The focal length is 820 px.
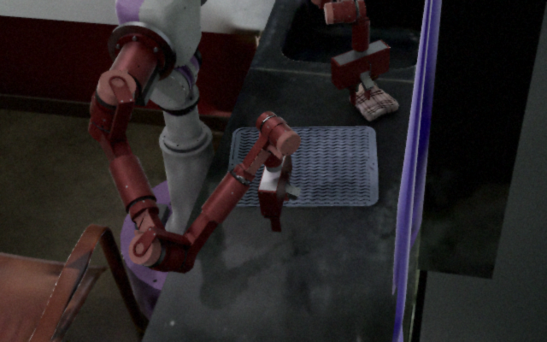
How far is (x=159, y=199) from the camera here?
288.1 centimetres

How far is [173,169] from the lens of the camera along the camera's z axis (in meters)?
2.48

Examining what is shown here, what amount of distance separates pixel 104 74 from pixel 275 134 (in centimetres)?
42.9

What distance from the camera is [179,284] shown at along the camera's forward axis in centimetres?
196.1

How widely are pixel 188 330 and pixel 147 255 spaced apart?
24.9cm

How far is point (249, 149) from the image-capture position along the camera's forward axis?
227.9 centimetres

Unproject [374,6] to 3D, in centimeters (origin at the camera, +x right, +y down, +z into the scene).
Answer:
(35.6, -57.8, 287.5)

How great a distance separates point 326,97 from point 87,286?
0.91 m

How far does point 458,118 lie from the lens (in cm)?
132.9

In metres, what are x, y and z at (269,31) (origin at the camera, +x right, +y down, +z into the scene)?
(-0.013, -0.457, 2.676)

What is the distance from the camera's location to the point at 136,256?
172.7cm

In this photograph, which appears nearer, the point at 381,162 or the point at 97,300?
the point at 381,162

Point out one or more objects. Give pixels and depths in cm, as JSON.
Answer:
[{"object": "chair", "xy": [57, 300], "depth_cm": 218.9}]

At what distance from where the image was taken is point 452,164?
1.40 m

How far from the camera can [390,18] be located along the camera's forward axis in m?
2.90

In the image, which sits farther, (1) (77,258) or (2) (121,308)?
(2) (121,308)

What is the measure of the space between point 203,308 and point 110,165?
395 mm
